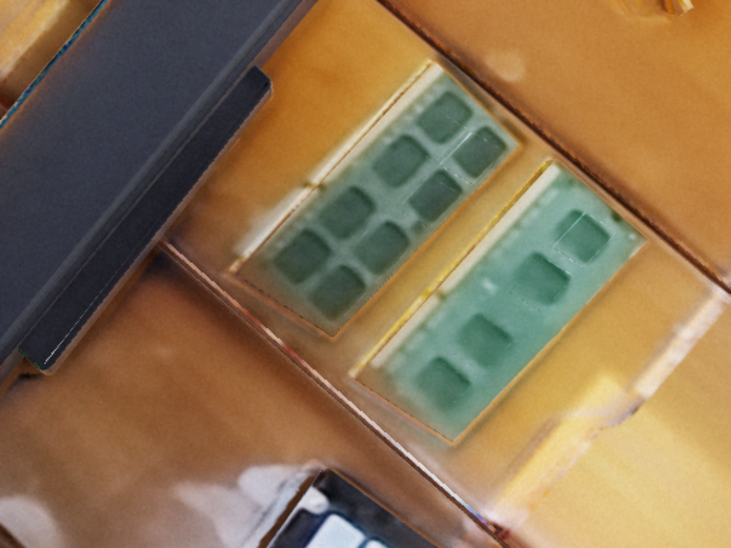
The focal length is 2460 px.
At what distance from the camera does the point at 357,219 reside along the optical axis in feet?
1.94

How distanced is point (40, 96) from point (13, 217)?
3.0 cm

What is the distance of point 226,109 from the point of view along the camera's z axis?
23.08 inches

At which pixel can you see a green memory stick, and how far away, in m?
[416,153], 0.593 m

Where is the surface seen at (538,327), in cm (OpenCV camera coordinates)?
(4.1, 1.3, 58.5)

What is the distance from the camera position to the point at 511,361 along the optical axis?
1.914ft

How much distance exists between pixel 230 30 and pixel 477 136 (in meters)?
0.07

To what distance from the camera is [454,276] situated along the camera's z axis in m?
0.59

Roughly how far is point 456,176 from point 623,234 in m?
0.04

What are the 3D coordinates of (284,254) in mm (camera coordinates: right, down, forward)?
(-19, -5, 590)

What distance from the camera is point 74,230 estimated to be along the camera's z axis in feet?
1.88

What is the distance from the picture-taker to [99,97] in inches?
22.83

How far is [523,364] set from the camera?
583 mm

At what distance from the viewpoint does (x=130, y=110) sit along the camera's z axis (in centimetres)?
57.9

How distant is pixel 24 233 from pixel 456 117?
0.11 m
